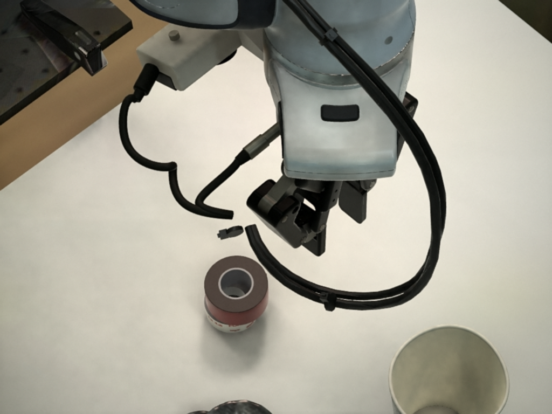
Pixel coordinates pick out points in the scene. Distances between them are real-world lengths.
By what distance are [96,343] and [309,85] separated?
484 millimetres

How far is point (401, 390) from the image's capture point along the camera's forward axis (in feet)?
3.765

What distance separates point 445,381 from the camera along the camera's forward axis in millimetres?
1175

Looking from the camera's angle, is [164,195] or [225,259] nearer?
[225,259]

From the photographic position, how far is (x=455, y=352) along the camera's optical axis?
1.134 metres

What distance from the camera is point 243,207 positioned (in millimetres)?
1316

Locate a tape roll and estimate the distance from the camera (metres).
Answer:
[254,302], 1.220 metres

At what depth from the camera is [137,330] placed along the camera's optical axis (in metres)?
1.260

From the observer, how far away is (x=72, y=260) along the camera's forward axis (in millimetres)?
1295

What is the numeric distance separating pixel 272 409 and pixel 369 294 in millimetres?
394

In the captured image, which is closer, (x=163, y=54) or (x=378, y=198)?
(x=163, y=54)

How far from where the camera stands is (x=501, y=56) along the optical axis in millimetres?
1389

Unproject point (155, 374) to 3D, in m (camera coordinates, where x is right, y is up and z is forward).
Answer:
(-0.100, -0.140, 1.239)

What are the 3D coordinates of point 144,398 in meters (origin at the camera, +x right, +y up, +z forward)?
(-0.109, -0.158, 1.229)

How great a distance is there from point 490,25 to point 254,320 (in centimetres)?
37.7

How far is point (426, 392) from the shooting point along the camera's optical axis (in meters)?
1.187

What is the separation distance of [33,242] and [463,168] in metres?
0.386

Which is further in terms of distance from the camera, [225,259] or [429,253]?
[225,259]
